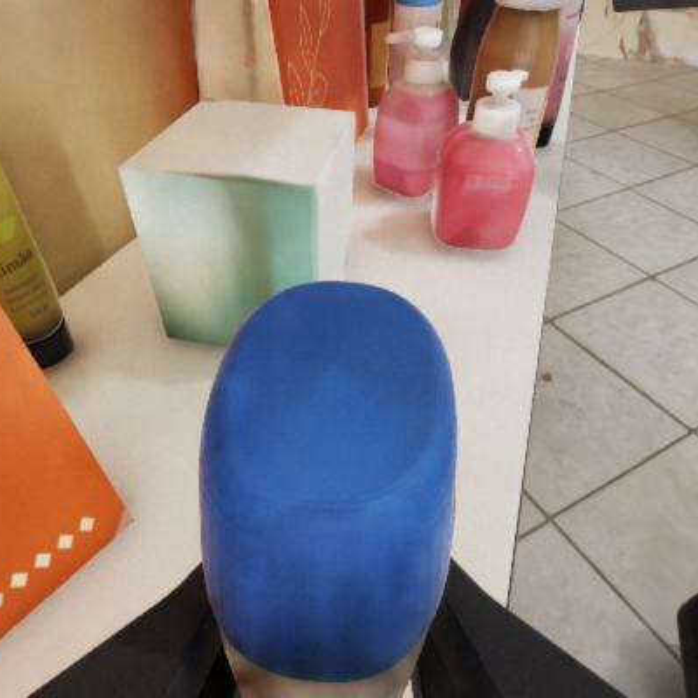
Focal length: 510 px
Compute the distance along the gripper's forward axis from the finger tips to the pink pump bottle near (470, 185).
25.8 cm
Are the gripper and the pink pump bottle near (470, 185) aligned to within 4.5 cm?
No
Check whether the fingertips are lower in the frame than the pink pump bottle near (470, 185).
Yes
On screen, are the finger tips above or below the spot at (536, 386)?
Below
